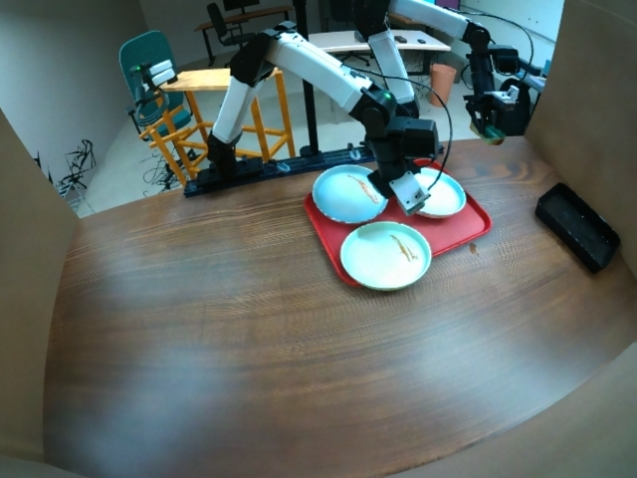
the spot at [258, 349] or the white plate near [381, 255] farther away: white plate near [381, 255]
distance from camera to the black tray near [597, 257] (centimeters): 53.6
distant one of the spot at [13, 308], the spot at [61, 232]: spot at [61, 232]
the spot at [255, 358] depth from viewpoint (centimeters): 50.3
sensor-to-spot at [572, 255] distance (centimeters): 55.9
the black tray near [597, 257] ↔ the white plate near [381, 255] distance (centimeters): 62.3
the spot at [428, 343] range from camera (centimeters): 49.1
